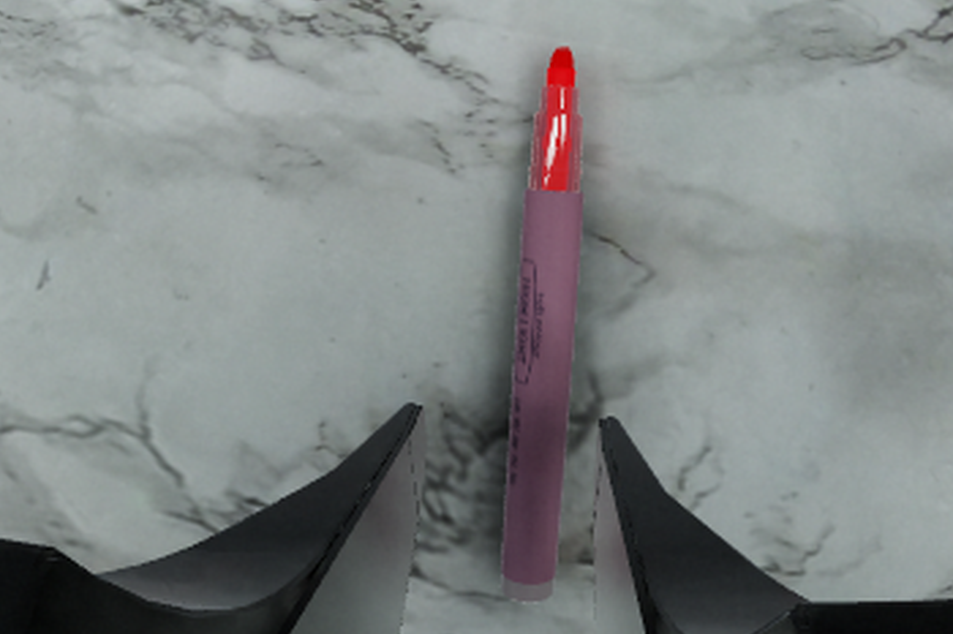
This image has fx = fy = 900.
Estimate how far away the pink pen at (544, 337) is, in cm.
16.8
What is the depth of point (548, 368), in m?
0.16
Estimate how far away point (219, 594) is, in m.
0.06
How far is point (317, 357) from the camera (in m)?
0.17
